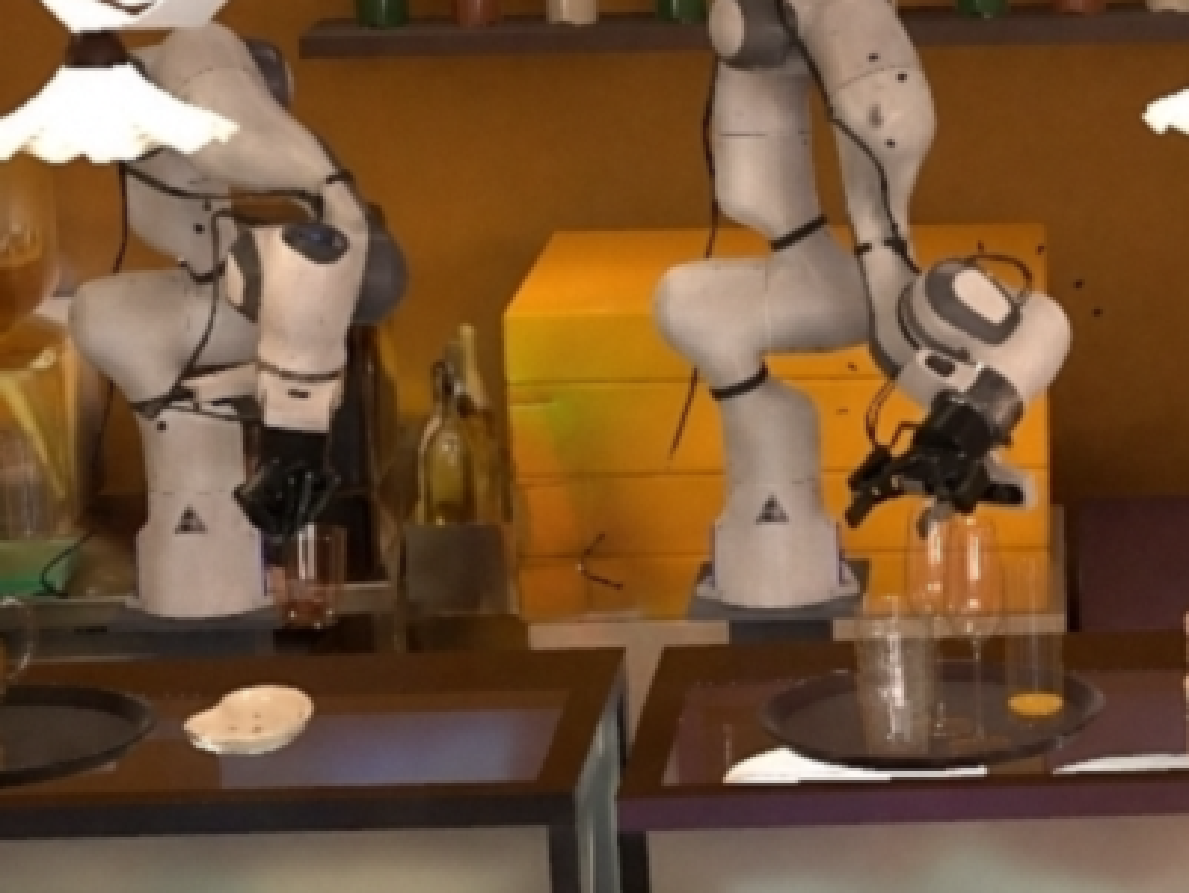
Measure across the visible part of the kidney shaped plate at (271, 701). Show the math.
Real span: about 14.0 cm
Edges: (184, 726), (311, 705)
Span in the image = sqrt((311 - 184)^2 + (726 - 705)^2) = 129 px
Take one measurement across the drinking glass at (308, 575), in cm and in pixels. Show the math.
Real span: about 7.3 cm
Edges: (270, 575), (343, 575)
Span in the image = 343 - 270 = 73 px
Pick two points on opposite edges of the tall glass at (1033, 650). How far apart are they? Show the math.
Real span: about 17.5 cm
Edges: (1031, 558), (1036, 729)
Span in the image = sqrt((1036 - 1031)^2 + (729 - 558)^2) = 171 px
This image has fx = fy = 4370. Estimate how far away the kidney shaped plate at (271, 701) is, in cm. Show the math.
Depth = focal length * real span / span in the image = 4370 * 14.0 / 129 = 474.3 cm
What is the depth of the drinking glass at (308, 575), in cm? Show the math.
Depth = focal length * real span / span in the image = 4370 * 7.3 / 73 = 437.0 cm
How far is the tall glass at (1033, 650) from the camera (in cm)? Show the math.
Depth = focal length * real span / span in the image = 4370 * 17.5 / 171 = 447.2 cm
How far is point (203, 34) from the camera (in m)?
4.561
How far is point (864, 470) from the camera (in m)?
4.588
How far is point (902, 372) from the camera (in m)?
4.616
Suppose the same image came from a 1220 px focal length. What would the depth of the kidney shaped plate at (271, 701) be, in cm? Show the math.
Depth = focal length * real span / span in the image = 1220 * 14.0 / 129 = 132.4 cm
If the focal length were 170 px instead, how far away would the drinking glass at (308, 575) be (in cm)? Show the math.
Depth = focal length * real span / span in the image = 170 * 7.3 / 73 = 17.0 cm
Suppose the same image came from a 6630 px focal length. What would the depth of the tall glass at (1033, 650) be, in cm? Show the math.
Depth = focal length * real span / span in the image = 6630 * 17.5 / 171 = 678.5 cm
